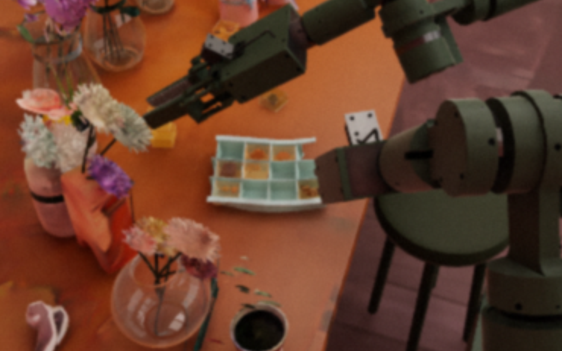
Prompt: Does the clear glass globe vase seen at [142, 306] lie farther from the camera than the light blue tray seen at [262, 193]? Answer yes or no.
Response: No.

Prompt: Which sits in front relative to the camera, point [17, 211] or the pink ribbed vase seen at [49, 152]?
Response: The pink ribbed vase seen at [49, 152].

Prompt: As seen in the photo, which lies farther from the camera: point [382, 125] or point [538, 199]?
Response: Point [382, 125].

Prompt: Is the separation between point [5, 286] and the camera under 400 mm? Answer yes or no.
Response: No.

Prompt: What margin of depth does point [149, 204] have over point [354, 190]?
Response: 384 mm.

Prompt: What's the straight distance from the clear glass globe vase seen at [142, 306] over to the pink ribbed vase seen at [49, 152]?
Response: 176 mm.

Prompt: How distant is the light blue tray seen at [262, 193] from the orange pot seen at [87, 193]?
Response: 238 mm.

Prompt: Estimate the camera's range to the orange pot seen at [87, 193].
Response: 751 mm.

